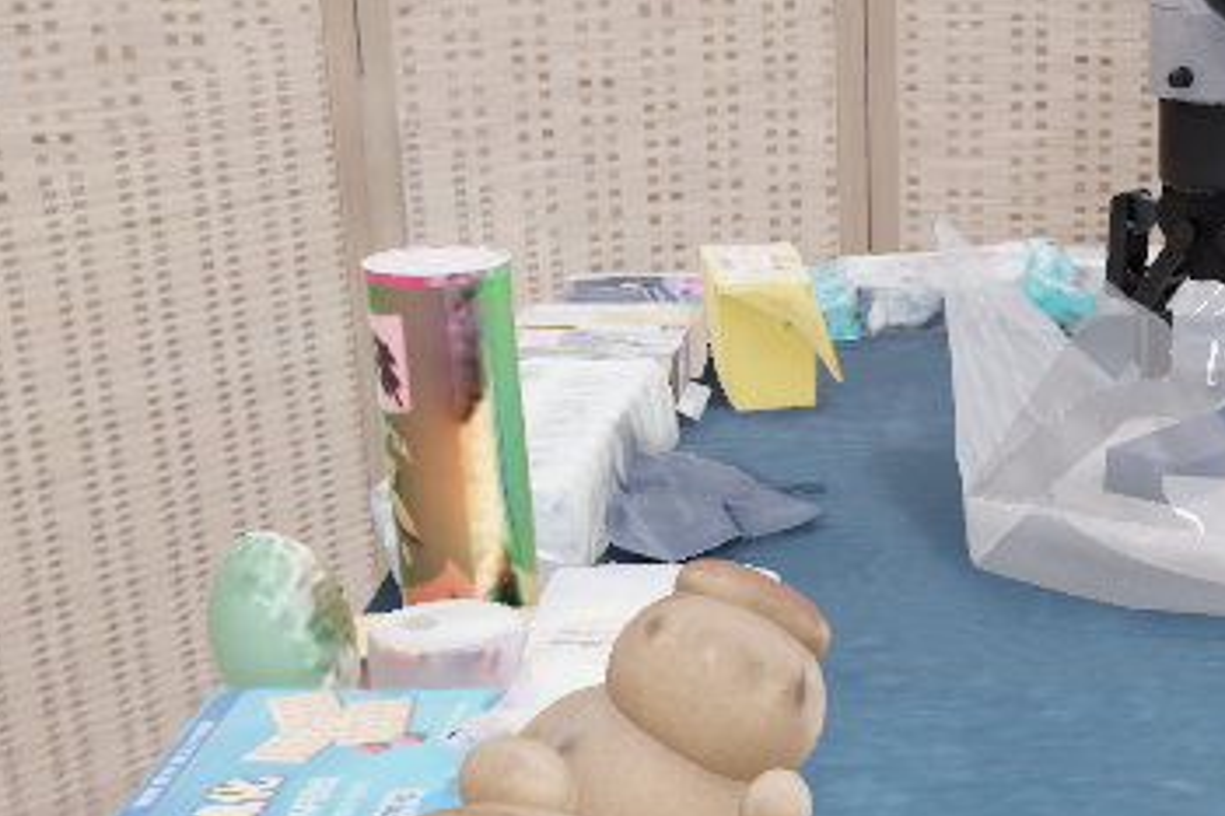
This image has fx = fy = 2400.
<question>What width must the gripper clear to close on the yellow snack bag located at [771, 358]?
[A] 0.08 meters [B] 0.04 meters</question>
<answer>A</answer>
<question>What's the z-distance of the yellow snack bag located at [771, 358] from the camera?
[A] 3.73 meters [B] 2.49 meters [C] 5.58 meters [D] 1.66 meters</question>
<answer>D</answer>
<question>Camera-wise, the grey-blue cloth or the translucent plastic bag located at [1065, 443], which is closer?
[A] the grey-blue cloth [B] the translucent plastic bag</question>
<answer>B</answer>
